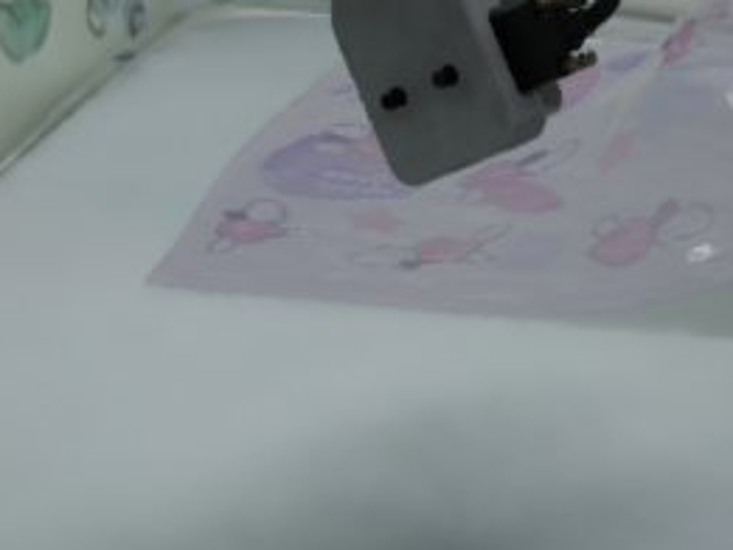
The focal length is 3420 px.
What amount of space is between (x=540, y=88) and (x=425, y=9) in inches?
1.50

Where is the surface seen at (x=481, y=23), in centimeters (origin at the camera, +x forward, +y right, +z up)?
(90.1, 3.0, 6.6)

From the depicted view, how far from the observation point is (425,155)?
92.3 cm

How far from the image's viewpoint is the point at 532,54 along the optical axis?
0.90m

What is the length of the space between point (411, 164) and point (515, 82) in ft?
0.13

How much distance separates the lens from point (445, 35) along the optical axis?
90.5 centimetres

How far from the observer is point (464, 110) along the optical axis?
90.9 cm

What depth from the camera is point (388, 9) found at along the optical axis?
3.005 feet

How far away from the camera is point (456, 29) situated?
902 millimetres

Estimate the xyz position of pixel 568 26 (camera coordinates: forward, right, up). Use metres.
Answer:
(0.889, 0.053, 0.065)

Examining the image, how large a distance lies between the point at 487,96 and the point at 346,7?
51 mm

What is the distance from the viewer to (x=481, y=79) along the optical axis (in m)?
0.90

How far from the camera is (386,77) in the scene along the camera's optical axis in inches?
36.34
